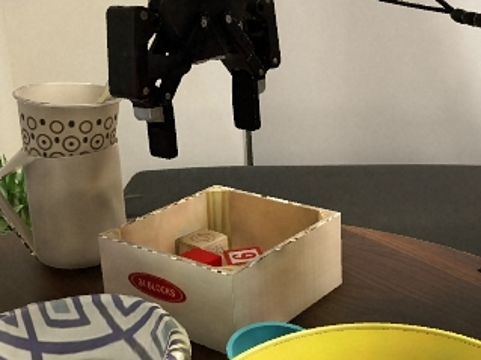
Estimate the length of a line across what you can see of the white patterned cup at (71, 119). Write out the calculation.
Actual span ≈ 7.6 cm
Endpoints: (19, 119), (117, 119)
Span in pixels = 117 - 19 = 98 px
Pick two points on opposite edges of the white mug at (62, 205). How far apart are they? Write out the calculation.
Actual span ≈ 10.1 cm
Endpoints: (1, 213), (123, 199)
Span in pixels = √((123 - 1)² + (213 - 199)²) = 123 px
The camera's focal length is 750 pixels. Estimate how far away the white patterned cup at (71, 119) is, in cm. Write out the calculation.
Depth = focal length × actual span / span in pixels = 750 × 7.6 / 98 = 58.2 cm
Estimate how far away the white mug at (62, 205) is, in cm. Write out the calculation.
Depth = focal length × actual span / span in pixels = 750 × 10.1 / 123 = 61.6 cm
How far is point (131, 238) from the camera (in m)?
0.58
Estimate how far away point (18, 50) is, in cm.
186.6
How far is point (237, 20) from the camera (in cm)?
54.7
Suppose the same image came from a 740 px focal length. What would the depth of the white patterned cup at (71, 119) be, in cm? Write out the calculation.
Depth = focal length × actual span / span in pixels = 740 × 7.6 / 98 = 57.4 cm
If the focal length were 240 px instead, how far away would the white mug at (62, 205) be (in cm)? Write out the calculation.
Depth = focal length × actual span / span in pixels = 240 × 10.1 / 123 = 19.7 cm
